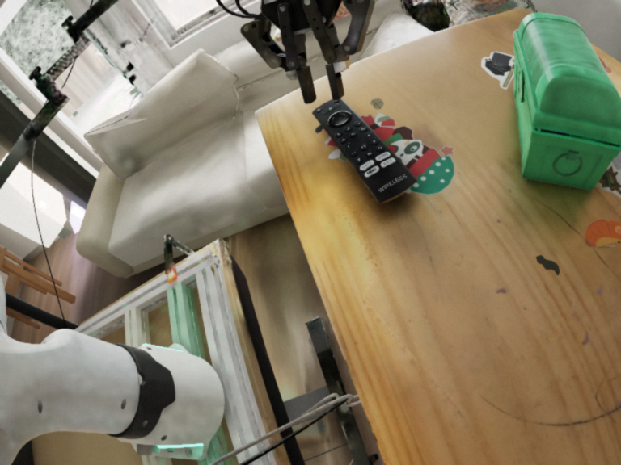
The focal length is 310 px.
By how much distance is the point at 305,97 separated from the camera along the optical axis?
0.29 metres

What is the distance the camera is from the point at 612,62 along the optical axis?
22.9cm

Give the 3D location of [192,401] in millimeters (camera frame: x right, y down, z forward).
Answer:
(-148, 213, 331)

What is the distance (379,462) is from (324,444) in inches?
8.46

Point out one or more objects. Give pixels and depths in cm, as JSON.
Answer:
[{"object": "black remote", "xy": [377, 173], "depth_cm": 25.2}, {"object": "green treasure chest", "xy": [559, 64], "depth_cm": 14.0}]

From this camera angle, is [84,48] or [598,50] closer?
[598,50]

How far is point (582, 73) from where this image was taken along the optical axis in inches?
5.01

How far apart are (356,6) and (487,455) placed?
35.0cm

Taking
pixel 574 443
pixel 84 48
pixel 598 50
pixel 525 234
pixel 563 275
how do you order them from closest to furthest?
pixel 574 443 → pixel 563 275 → pixel 525 234 → pixel 598 50 → pixel 84 48

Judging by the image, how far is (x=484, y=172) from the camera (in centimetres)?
23.3

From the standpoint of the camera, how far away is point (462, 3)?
975 mm

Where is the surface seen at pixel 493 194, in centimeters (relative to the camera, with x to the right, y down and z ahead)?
(14.9, -3.1, 22.1)

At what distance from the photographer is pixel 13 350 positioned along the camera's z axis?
143 mm

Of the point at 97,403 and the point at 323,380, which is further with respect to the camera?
the point at 323,380

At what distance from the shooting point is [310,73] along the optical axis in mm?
291

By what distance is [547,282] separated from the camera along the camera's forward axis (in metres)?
0.17

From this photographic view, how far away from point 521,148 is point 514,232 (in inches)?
3.43

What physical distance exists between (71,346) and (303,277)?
1.15 metres
